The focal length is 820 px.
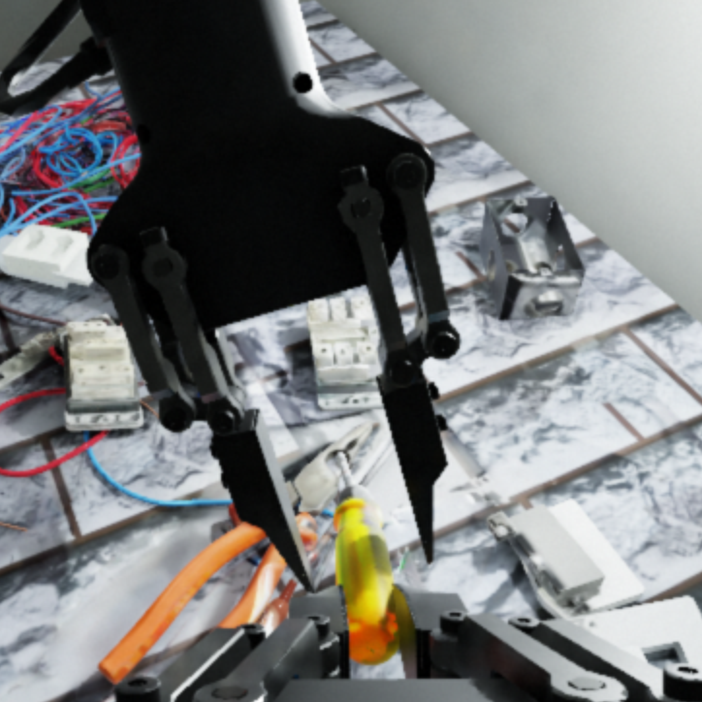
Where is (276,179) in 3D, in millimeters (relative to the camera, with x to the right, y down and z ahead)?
(-19, -43, 210)

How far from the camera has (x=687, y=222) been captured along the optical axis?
616 mm

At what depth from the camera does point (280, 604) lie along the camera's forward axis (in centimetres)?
43.8

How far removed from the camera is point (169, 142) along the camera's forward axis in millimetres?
199

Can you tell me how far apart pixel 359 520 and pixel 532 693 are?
0.429 ft

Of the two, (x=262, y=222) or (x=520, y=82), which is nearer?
(x=262, y=222)

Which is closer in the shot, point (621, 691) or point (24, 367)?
point (621, 691)

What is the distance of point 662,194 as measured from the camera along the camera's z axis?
0.630m

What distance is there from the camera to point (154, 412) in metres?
0.547

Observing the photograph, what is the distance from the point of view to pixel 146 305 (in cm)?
21.7

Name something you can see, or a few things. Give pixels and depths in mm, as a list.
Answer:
- yellow screwdriver (375, 646): 202 mm
- dark metal wall box (532, 297): 608 mm
- orange handled pliers (154, 619): 426 mm
- cream socket (94, 350): 537 mm

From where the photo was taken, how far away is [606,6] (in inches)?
24.61

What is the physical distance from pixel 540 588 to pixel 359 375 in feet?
0.597

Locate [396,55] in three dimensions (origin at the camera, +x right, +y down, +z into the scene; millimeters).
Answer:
(46, -312, 911)

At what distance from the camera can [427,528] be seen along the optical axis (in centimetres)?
24.3

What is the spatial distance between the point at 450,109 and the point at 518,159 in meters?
0.113

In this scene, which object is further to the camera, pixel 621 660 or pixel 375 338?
pixel 375 338

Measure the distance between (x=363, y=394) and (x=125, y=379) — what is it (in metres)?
0.159
